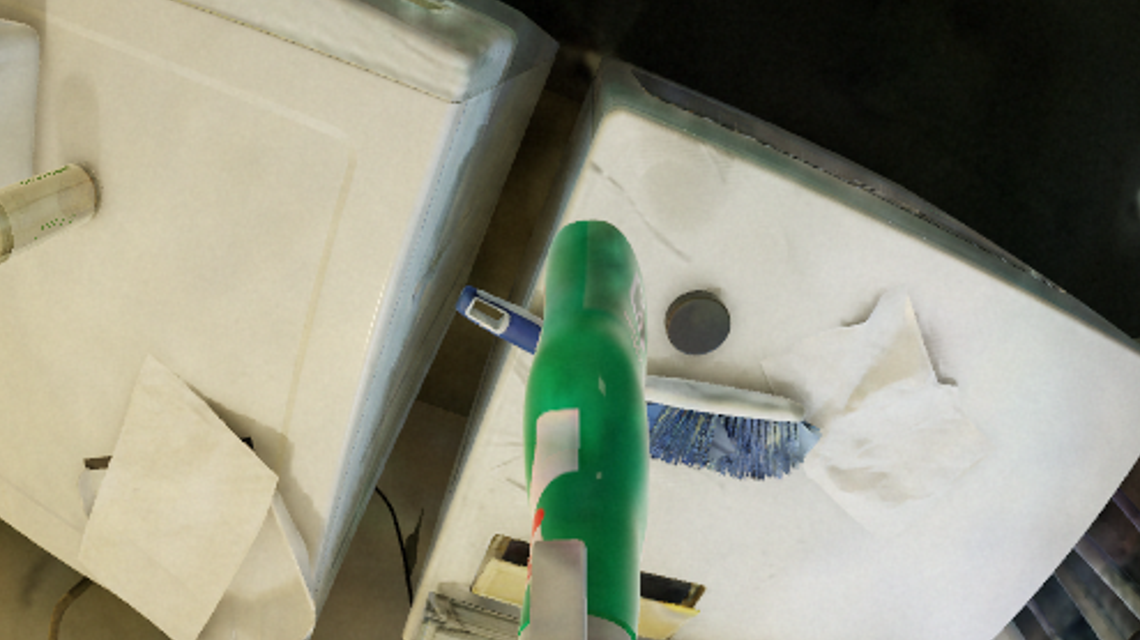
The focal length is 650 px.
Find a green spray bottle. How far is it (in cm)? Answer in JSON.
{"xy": [576, 500], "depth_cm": 19.5}
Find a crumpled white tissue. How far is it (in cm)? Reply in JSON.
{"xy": [869, 473], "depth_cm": 55.4}
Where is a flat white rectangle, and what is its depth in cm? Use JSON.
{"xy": [210, 526], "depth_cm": 46.5}
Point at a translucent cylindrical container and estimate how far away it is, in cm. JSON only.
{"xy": [44, 194], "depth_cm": 33.1}
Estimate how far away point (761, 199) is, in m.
0.472
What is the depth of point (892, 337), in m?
0.509
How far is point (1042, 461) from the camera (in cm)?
55.9
